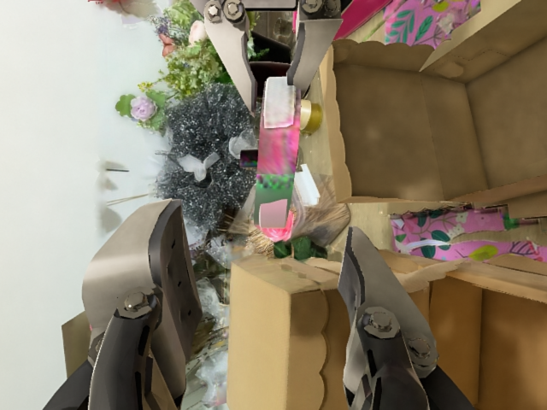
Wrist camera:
Query: How far off is the surface at column 448, row 299 from the open brown box at column 456, row 130? A rough figure will do.
Result: Going straight from the open brown box at column 456, row 130 to the surface at column 448, row 299 covers 18 cm.
Query: Compute the depth of the open brown box at column 456, row 130 in camera coordinates. A rough figure will do.
Result: From where the picture was taken, the open brown box at column 456, row 130 is about 36 cm away.
Query: whats closer to the camera the surface at column 450, row 154 or the surface at column 448, row 299
Result: Checking the surface at column 450, row 154 against the surface at column 448, row 299, the one with less depth is the surface at column 448, row 299.
Query: What distance separates the surface at column 138, row 341 from the camera? A rough figure will do.
Result: Measured from the camera, the surface at column 138, row 341 is 7 cm away.
Query: How far is the surface at column 436, row 287 from where the picture was taken? A rough figure will do.
Result: The surface at column 436, row 287 lies at roughly 29 cm from the camera.
